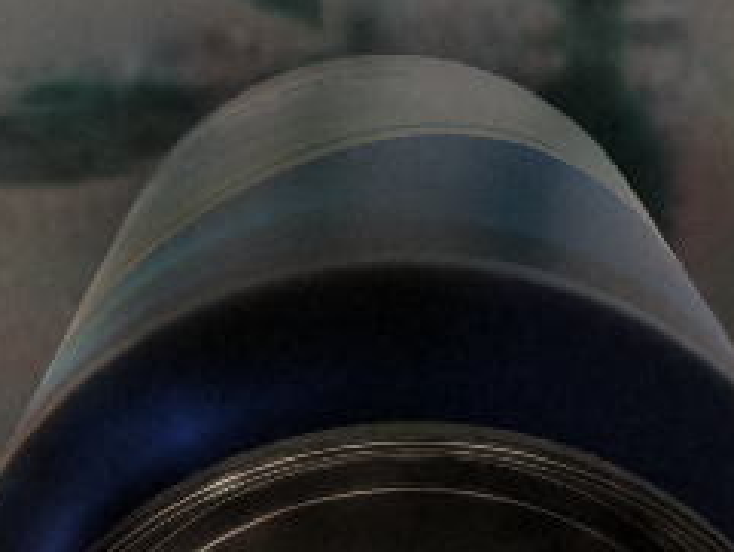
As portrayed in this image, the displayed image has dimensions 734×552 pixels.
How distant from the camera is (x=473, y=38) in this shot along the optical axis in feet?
0.767

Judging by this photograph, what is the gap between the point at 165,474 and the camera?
4.77 inches

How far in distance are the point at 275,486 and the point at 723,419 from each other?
0.094ft

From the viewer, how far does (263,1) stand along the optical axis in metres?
0.233

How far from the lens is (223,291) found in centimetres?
13.2

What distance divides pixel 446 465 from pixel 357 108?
74 millimetres

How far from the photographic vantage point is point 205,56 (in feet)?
0.769

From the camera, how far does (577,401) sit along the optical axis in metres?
0.122

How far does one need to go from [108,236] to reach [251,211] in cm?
8.8

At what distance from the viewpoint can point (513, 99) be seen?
211 millimetres

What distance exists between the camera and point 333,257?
0.133m

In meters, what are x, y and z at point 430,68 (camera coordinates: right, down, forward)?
(0.007, -0.022, 0.215)

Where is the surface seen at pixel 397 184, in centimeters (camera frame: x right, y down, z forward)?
(0.2, -0.7, 15.4)

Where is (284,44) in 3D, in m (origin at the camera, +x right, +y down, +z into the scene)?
(-0.010, -0.027, 0.234)

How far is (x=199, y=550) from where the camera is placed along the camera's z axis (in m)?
0.121
